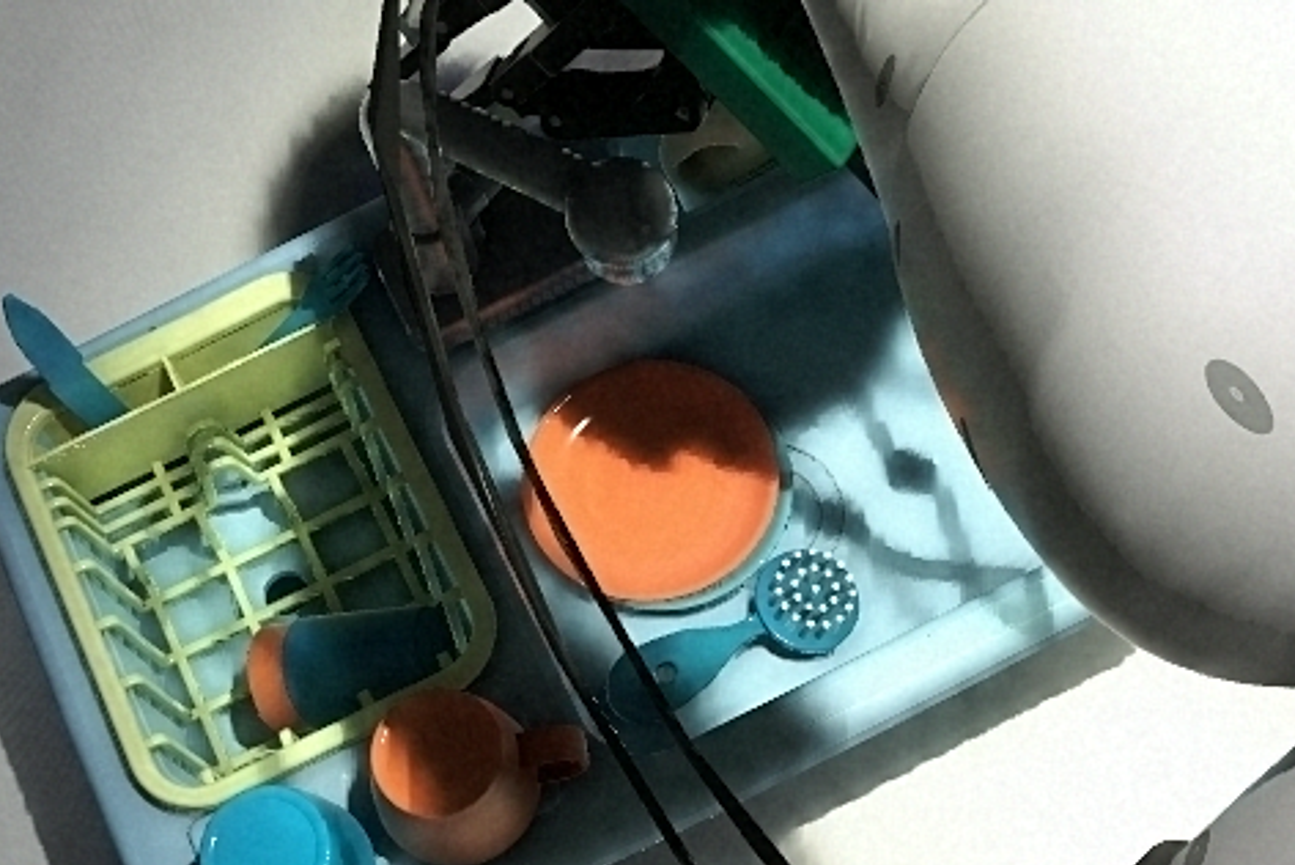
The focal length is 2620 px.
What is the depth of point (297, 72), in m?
1.145
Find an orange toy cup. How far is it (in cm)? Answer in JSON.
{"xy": [492, 775], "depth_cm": 86.7}
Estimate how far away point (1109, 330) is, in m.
0.377
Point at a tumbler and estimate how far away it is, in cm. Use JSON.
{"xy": [259, 663], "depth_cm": 95.9}
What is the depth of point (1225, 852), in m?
0.399
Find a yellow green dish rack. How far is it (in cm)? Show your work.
Position in the image: (190, 413)
Edge pixels: (71, 624), (419, 456)
Size in the image = √((419 − 71)² + (624 − 456)²) = 386 px
Physical size ≈ 14.0 cm
Depth = focal length × physical size ÷ size in the image = 2620 × 14.0 ÷ 386 = 95.0 cm
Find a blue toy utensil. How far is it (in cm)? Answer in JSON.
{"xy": [794, 583], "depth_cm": 95.6}
